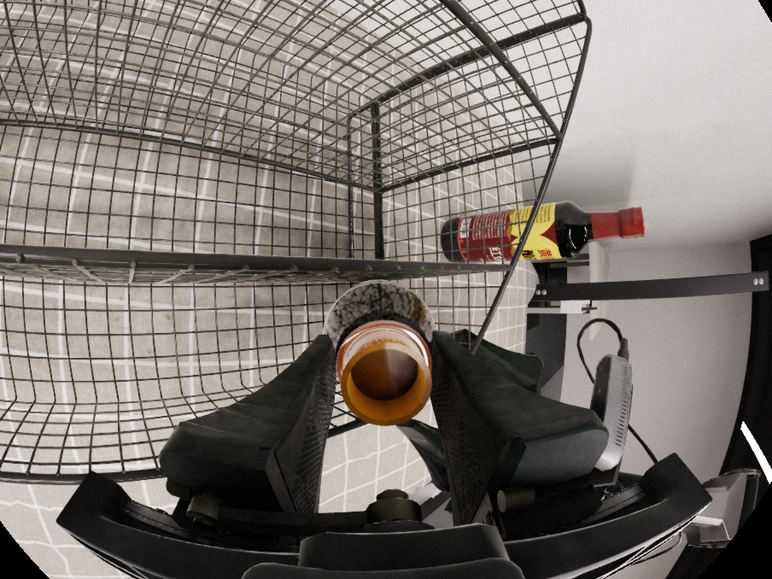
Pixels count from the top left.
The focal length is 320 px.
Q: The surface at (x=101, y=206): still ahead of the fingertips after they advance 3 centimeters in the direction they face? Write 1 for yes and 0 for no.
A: 1
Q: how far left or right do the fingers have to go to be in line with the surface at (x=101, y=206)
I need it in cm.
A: left 17.6
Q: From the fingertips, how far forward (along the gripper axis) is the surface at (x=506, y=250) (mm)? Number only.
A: 223
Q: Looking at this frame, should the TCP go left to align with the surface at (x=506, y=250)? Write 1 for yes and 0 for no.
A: 0
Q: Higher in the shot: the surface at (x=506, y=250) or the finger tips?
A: the surface at (x=506, y=250)
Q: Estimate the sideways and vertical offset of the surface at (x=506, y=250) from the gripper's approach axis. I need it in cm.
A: right 14.7 / down 2.3
